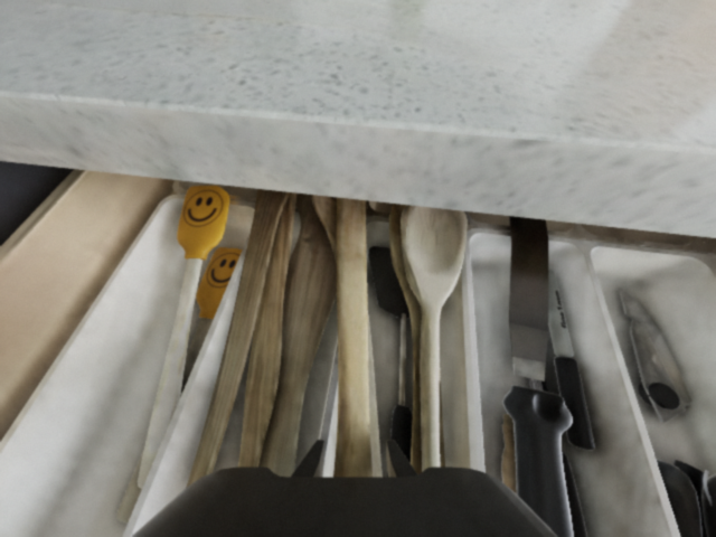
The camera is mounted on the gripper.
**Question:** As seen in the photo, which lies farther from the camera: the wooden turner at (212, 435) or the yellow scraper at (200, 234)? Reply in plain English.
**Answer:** Depth comparison of the wooden turner at (212, 435) and the yellow scraper at (200, 234): the farther is the yellow scraper.

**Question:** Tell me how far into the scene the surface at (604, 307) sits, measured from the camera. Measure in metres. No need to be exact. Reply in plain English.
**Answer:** By my estimate, the surface at (604, 307) is 0.16 m from the camera.

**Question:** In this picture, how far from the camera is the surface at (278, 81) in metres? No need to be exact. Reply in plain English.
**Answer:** The surface at (278, 81) lies at roughly 0.08 m from the camera.

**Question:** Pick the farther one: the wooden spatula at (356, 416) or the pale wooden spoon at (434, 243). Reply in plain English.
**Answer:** As for the wooden spatula at (356, 416) and the pale wooden spoon at (434, 243), the farther away is the pale wooden spoon.

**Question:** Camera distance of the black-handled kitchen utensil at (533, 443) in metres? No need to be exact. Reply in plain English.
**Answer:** Looking through the camera, the black-handled kitchen utensil at (533, 443) is about 0.13 m away.

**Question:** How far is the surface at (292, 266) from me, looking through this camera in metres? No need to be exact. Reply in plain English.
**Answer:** From where the picture was taken, the surface at (292, 266) is about 0.18 m away.

